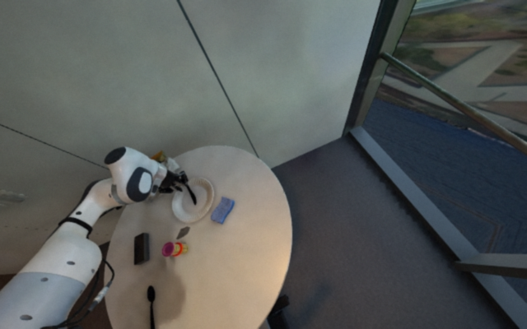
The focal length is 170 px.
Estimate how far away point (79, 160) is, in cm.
105.8
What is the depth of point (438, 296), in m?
1.261
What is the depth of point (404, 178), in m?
1.609
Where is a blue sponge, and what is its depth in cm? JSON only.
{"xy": [223, 213], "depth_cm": 75.5}
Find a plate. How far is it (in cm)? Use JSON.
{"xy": [196, 184], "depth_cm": 87.8}
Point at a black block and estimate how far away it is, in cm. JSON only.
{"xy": [143, 247], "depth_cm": 75.5}
